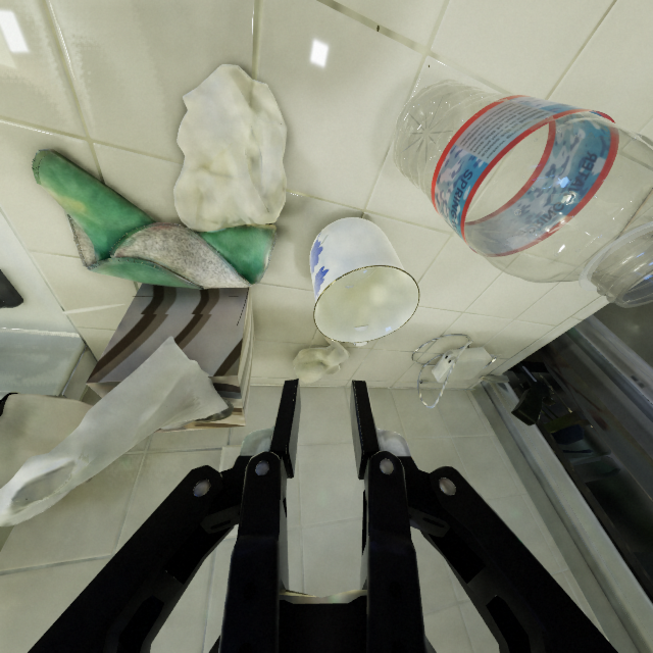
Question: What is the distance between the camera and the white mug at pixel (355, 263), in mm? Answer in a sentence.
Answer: The white mug at pixel (355, 263) appears at a camera distance of 186 millimetres.

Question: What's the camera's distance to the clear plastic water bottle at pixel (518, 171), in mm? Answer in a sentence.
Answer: In camera coordinates, the clear plastic water bottle at pixel (518, 171) has a depth of 96 millimetres.

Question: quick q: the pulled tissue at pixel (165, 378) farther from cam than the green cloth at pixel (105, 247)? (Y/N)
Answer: N

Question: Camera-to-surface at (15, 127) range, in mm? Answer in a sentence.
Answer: The distance between the lens and the surface at (15, 127) is 173 millimetres.

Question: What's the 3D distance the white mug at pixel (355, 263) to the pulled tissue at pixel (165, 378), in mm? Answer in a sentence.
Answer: The distance separating the white mug at pixel (355, 263) and the pulled tissue at pixel (165, 378) is roughly 153 millimetres.

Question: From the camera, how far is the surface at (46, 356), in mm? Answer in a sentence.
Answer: The photo places the surface at (46, 356) at a depth of 322 millimetres.

